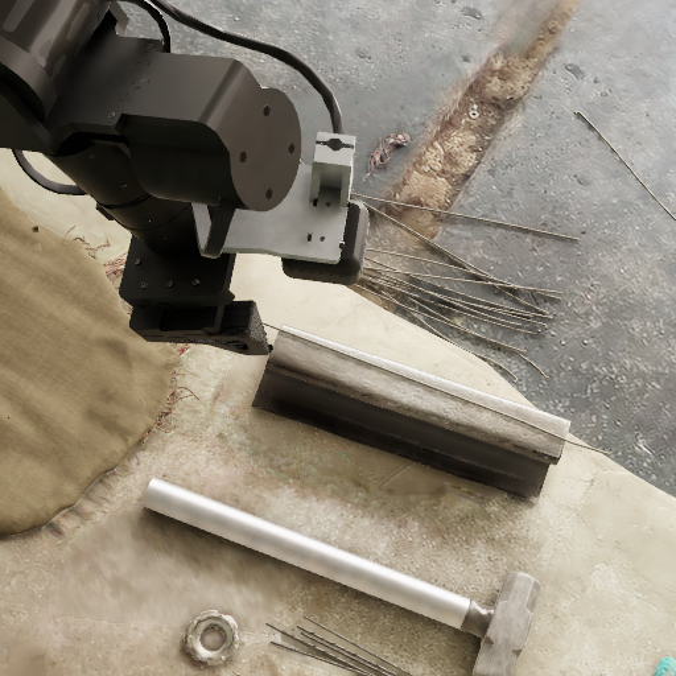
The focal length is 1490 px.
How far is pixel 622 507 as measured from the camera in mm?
1171

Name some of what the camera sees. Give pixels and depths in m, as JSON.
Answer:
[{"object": "grey metal bar", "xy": [334, 395], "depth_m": 1.176}, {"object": "silver ring", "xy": [218, 618], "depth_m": 1.101}, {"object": "sledgehammer", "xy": [461, 611], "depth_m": 1.099}]

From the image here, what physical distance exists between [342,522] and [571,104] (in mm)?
524

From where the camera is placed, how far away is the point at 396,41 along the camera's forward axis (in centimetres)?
146.1

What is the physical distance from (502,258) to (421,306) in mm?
92

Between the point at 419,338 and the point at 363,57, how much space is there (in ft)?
1.19

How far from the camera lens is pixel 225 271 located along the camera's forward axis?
76.8 centimetres

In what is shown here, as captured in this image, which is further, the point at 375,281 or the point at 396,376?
the point at 375,281

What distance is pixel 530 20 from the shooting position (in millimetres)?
1480

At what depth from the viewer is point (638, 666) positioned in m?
1.12

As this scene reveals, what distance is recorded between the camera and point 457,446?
46.04 inches

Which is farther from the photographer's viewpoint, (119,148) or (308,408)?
(308,408)

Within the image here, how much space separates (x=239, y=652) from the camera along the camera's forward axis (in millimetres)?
1097

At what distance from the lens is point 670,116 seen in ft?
4.75

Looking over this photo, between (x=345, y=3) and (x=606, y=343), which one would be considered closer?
(x=606, y=343)

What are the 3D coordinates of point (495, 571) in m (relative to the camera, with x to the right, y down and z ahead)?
(0.121, 0.179, 1.142)

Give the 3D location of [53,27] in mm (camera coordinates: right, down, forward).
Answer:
(-124, -136, 650)

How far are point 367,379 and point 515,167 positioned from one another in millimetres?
370
